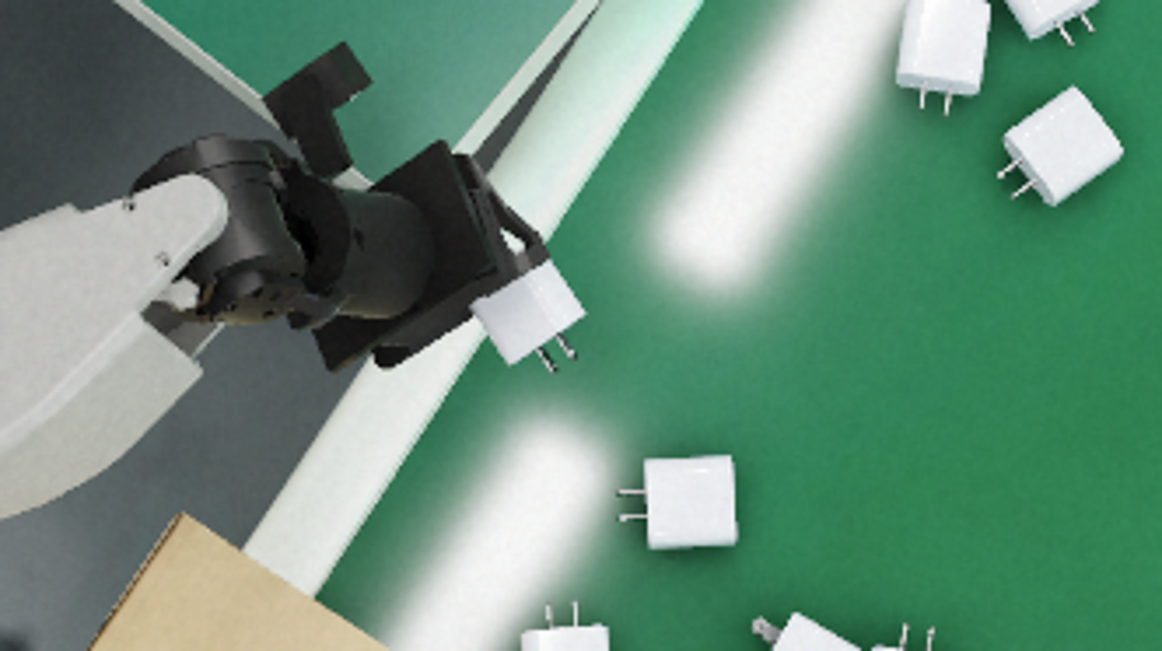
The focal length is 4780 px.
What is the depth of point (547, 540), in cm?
235.3
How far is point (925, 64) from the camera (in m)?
2.377
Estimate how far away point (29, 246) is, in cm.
205.1
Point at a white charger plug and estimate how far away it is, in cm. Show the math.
Position in the image: (551, 302)
Edges: (497, 349), (574, 297)
Span in the image = √((574 − 497)² + (349 − 297)²) = 93 px
True span ≈ 4.4 cm
Depth = focal length × true span ÷ span in the image = 4780 × 4.4 ÷ 93 = 226.2 cm
